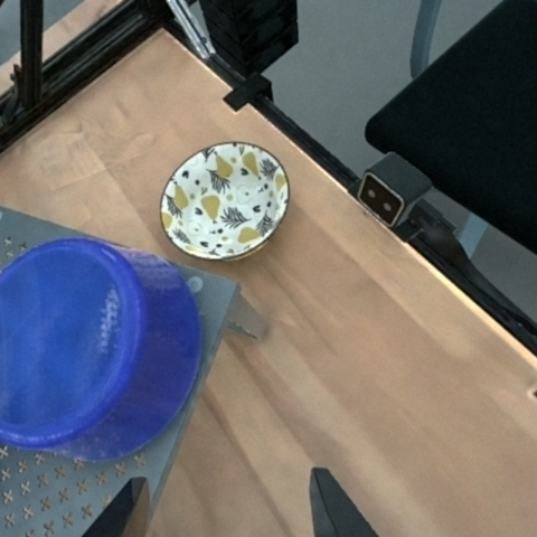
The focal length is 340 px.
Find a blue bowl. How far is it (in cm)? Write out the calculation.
Position in the image: (48, 383)
Endpoints: (61, 454), (103, 243)
Apparent size = sqrt((103 - 61)^2 + (454 - 243)^2) = 215 px
Physical size ≈ 9.2 cm
Distance from the camera = focal length * physical size / apparent size = 340 * 9.2 / 215 = 14.5 cm
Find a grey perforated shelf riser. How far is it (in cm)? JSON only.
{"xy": [228, 300], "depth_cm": 18.8}
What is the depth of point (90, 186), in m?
0.427
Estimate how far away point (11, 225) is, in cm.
24.8
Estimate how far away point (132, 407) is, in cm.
14.8
